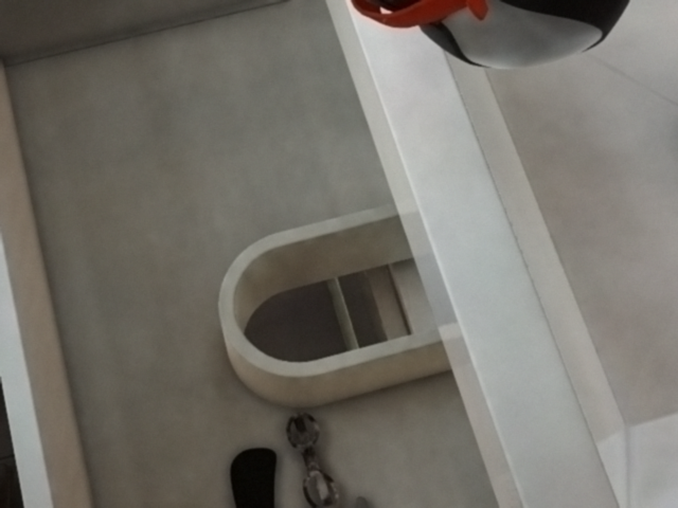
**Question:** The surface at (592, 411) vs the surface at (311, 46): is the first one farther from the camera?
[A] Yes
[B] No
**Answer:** [B]

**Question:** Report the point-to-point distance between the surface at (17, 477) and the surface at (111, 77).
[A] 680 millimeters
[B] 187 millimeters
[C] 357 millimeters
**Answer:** [A]

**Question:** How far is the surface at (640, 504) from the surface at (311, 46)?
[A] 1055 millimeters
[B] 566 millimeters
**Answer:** [B]

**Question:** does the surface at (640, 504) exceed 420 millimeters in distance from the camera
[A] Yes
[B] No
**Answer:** [A]

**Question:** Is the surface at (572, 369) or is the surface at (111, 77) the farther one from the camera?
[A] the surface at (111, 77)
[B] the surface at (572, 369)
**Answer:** [A]

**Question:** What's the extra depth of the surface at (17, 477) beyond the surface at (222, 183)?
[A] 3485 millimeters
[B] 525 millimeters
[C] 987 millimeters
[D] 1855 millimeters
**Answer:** [B]

